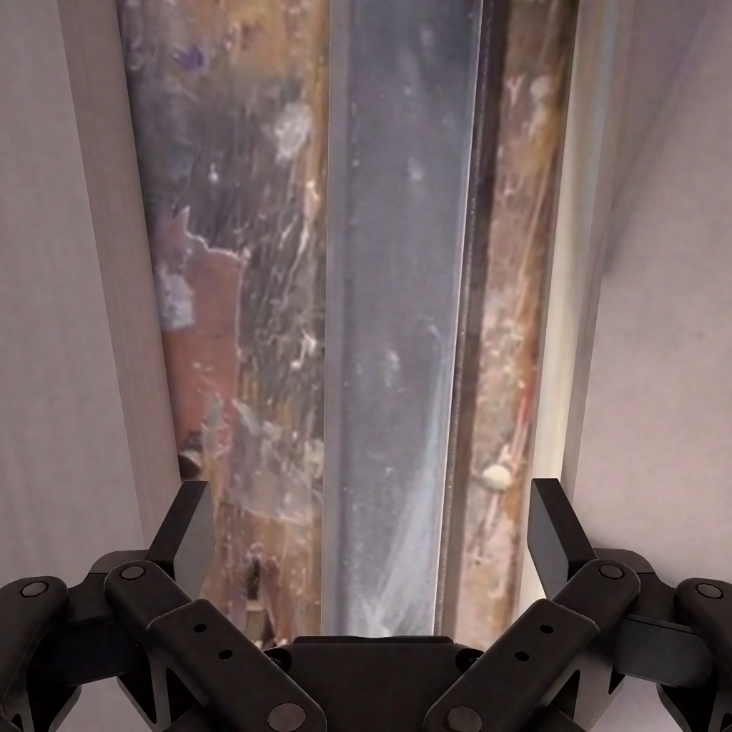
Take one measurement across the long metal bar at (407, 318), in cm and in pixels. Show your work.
Actual size ≈ 4.8 cm
Edges: (326, 317), (458, 319)
Size in pixels = √((458 - 326)² + (319 - 317)²) = 132 px
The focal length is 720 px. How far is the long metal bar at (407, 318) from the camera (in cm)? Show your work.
Distance = focal length × actual size / size in pixels = 720 × 4.8 / 132 = 26.2 cm
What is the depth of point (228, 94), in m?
0.243
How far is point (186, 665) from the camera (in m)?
0.119
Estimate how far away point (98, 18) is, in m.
0.219
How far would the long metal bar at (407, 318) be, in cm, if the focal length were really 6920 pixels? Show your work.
Distance = focal length × actual size / size in pixels = 6920 × 4.8 / 132 = 251.6 cm
